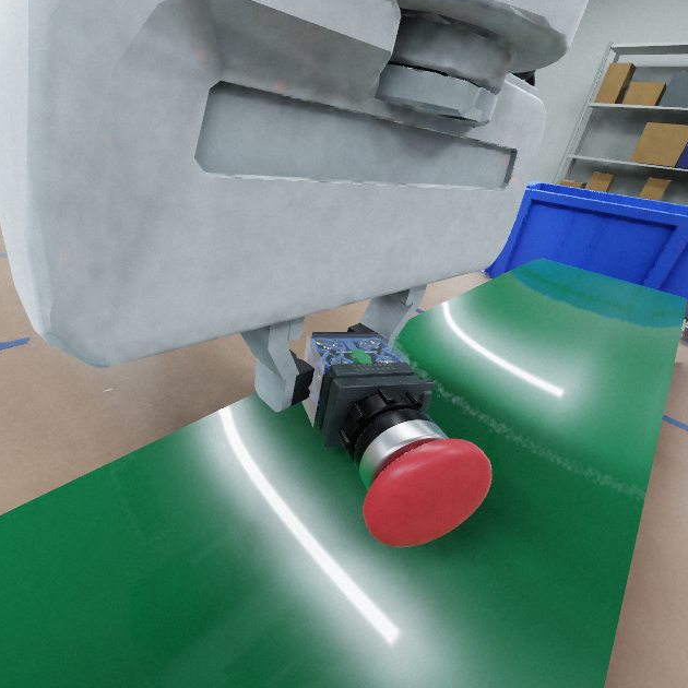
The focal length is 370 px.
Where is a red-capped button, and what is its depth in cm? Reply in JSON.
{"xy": [384, 414], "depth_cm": 11.8}
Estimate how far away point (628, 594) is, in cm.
19.0
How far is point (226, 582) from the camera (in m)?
0.112
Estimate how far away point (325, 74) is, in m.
0.073
